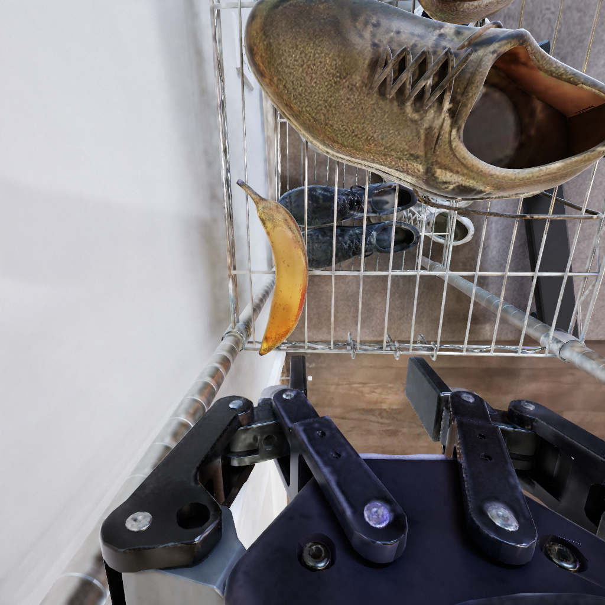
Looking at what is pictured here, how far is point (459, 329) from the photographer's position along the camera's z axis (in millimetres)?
968

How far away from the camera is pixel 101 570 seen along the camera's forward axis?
139 millimetres

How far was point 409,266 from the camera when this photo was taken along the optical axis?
92.1 centimetres

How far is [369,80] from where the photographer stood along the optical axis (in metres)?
0.231

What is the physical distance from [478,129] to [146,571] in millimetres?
334

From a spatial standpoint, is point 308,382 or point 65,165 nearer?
point 65,165

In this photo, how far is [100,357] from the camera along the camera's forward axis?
210 mm

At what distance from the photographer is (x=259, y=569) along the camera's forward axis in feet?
0.204

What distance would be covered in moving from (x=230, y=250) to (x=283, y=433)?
0.270 metres

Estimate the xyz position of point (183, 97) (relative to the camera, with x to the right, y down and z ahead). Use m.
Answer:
(-0.122, -0.211, 0.336)

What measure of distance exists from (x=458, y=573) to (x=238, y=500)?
0.496m

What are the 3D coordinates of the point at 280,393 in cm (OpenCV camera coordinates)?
(-0.8, 3.4, 12.1)

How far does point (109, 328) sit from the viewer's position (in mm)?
219

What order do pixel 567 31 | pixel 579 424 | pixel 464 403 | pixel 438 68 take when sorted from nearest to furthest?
pixel 464 403 → pixel 438 68 → pixel 567 31 → pixel 579 424

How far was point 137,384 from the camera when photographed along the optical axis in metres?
0.251

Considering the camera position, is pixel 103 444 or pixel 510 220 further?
pixel 510 220

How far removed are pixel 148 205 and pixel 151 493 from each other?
0.246m
